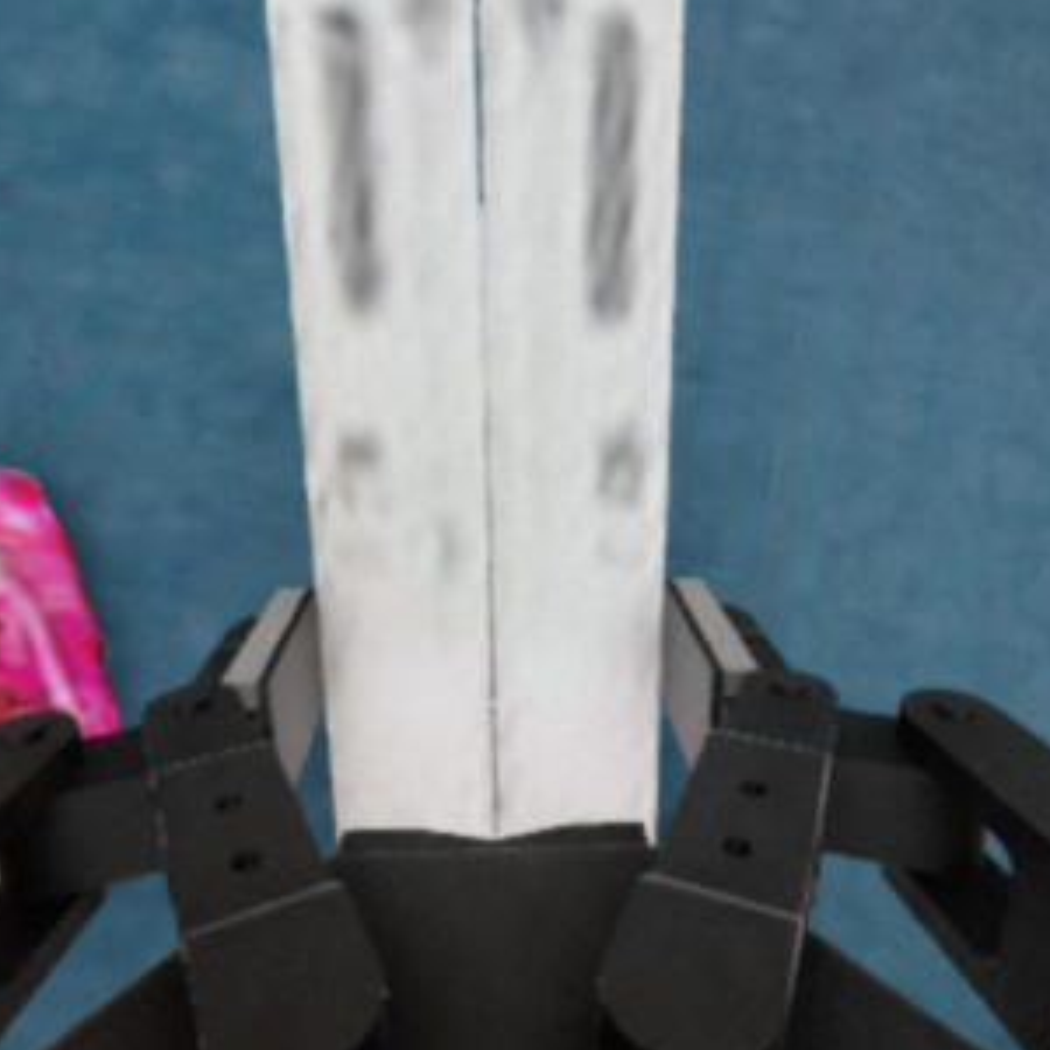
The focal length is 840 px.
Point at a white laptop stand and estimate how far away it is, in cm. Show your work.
Location: (519, 439)
Opposite edges: (294, 346), (671, 346)
Size in pixels = 671 - 294 = 377 px
Physical size ≈ 6.1 cm
Depth = focal length × physical size / size in pixels = 840 × 6.1 / 377 = 13.6 cm
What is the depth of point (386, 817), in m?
0.16
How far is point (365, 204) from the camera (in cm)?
12.9
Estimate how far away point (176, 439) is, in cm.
23.6
